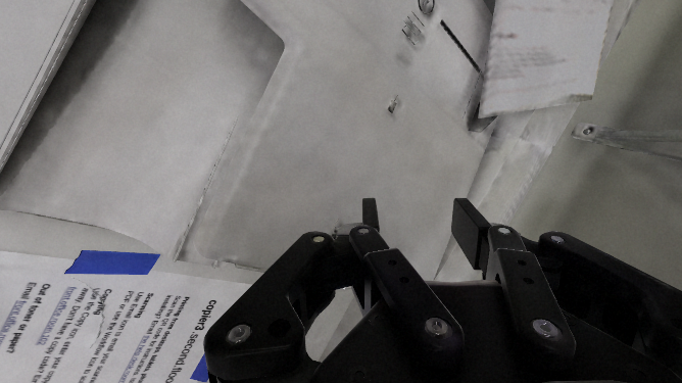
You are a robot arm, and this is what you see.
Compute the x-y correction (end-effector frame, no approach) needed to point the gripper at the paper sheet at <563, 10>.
right by 16.3 cm; up by 13.7 cm
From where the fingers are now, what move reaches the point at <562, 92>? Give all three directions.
right by 19.1 cm; up by 6.1 cm; forward by 17.5 cm
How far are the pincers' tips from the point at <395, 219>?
9.8 cm
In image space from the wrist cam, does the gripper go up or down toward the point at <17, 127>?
up
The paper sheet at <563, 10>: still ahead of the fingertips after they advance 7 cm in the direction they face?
yes
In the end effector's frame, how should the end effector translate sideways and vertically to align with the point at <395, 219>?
right by 0.2 cm; down by 4.7 cm
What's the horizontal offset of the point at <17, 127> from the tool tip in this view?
left by 23.7 cm
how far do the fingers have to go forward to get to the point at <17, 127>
2.3 cm
